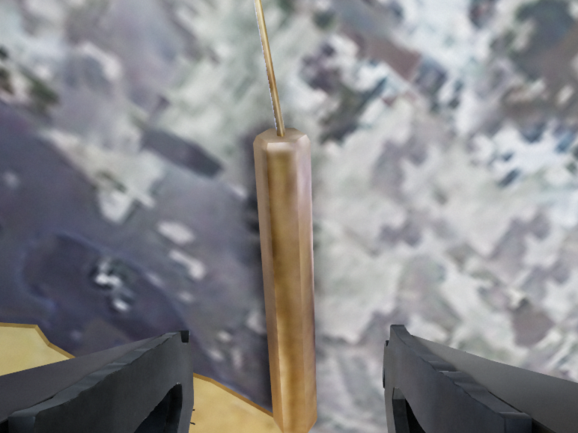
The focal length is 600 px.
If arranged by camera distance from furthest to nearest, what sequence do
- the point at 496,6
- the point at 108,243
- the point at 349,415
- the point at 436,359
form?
1. the point at 349,415
2. the point at 108,243
3. the point at 496,6
4. the point at 436,359

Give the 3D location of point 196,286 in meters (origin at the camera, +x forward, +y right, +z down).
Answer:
(0.140, -0.022, 0.016)

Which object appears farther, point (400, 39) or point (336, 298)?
point (336, 298)

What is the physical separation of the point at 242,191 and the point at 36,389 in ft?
0.229

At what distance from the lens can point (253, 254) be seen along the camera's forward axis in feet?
0.445

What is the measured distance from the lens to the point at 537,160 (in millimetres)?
124

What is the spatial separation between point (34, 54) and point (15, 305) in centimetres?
6.1

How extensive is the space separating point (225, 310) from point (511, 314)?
69 mm

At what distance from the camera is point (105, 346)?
0.149 meters

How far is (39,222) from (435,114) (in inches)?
3.46

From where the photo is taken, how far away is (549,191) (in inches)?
5.01

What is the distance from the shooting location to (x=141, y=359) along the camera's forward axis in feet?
0.274

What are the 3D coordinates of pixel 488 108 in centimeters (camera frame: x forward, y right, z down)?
(11.9, 4.0, -2.2)

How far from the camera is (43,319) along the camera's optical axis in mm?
145

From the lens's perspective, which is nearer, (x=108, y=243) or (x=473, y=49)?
(x=473, y=49)

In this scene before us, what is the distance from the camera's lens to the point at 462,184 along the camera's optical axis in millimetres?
127

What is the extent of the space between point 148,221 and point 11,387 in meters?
0.068

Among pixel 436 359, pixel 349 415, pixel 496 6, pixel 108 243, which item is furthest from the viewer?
pixel 349 415

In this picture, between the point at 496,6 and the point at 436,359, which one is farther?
the point at 496,6

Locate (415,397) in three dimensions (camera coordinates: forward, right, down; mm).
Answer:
(86, 18, 26)

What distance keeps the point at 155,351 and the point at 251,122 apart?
52 millimetres

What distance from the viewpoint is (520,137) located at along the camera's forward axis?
0.122 metres

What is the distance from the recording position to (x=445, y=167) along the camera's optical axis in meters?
0.125
